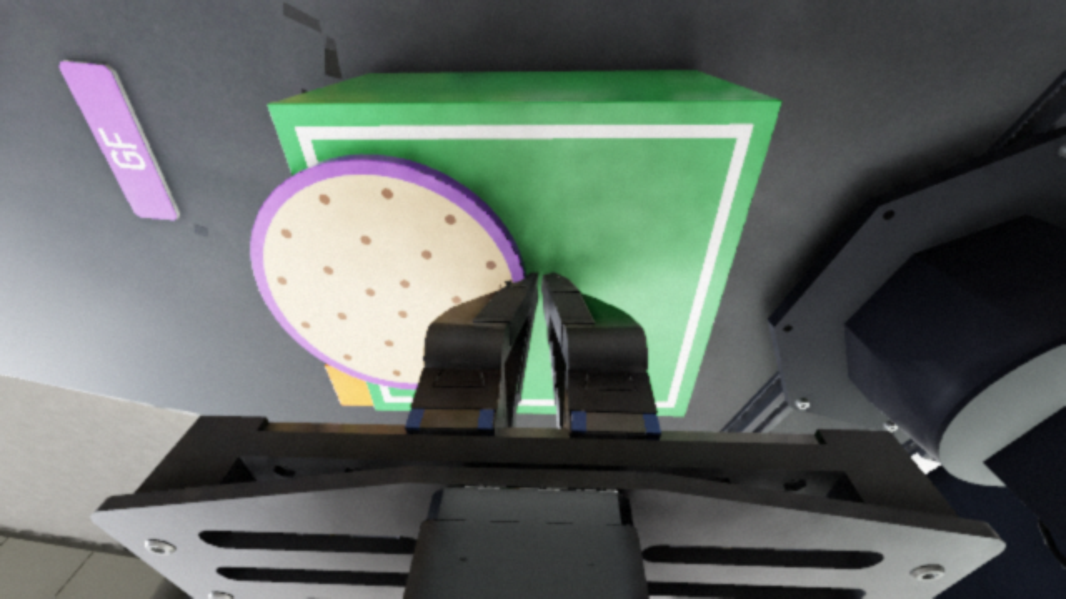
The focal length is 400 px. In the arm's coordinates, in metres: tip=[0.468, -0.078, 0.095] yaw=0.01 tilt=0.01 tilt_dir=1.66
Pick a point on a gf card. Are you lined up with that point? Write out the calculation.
Gf card: pixel (129, 145)
Going straight down, the gripper lands at: (541, 277)
Gap right in the picture ≈ -0.232 m
Gap up in the picture ≈ 0.033 m
Picture right, in the arm's axes = (cos(yaw), sin(yaw)) = (cos(0.01), sin(0.01)) = (1.000, 0.010)
Picture up, in the arm's axes = (-sin(yaw), cos(yaw)) = (-0.010, 1.000)
Move = gap right × picture right + gap up × picture up = -0.232 × (1.000, 0.010) + 0.033 × (-0.010, 1.000) = (-0.232, 0.031) m
New position = tip + move = (0.468, -0.078) + (-0.232, 0.031) = (0.236, -0.047) m
Distance to move = √((-0.232)² + 0.031²) = 0.234 m
Lined up (within 0.02 m)? 0.234 ≥ 0.02, so no
